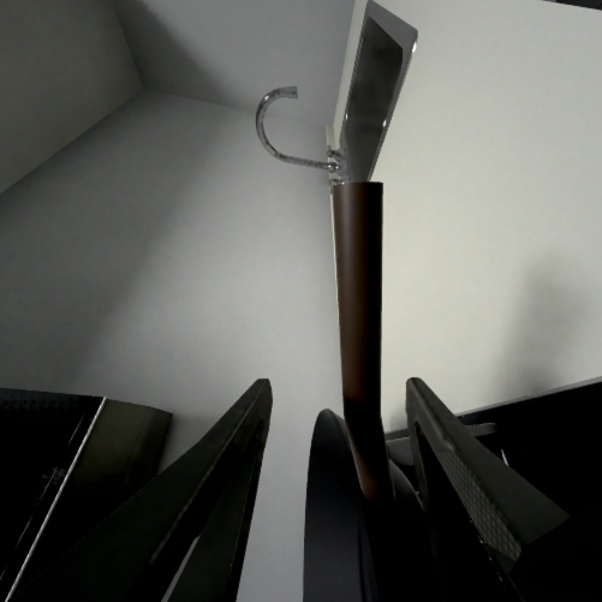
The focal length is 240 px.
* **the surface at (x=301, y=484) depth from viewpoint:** 16in
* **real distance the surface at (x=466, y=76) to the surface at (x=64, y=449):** 24in
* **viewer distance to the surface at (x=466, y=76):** 8in
